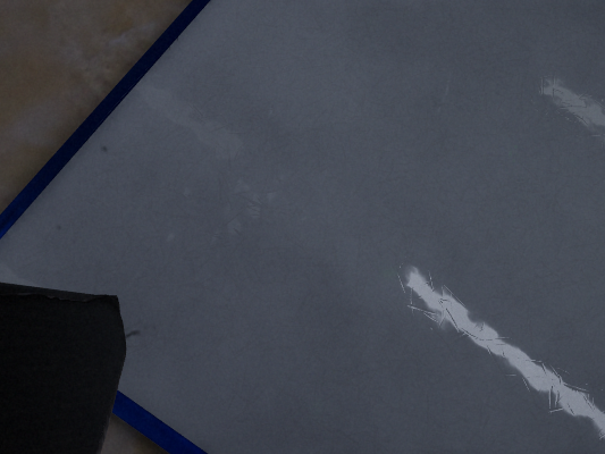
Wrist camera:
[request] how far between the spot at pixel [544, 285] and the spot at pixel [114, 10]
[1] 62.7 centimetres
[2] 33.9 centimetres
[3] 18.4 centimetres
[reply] [3]
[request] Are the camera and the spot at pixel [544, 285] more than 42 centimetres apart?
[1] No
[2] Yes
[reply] [1]
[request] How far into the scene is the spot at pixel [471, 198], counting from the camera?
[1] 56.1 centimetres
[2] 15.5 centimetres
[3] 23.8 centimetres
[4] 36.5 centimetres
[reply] [3]
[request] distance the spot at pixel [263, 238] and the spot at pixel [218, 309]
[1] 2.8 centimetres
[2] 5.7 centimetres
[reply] [1]
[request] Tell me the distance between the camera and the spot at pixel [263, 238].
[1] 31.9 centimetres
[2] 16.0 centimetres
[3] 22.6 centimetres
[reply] [3]
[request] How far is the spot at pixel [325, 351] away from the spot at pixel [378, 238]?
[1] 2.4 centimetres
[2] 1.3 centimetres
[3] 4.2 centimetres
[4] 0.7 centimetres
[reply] [3]
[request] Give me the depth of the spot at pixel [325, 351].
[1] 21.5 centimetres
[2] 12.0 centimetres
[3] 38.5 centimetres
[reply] [1]
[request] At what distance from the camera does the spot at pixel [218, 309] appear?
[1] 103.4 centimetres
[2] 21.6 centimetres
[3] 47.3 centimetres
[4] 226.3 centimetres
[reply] [2]
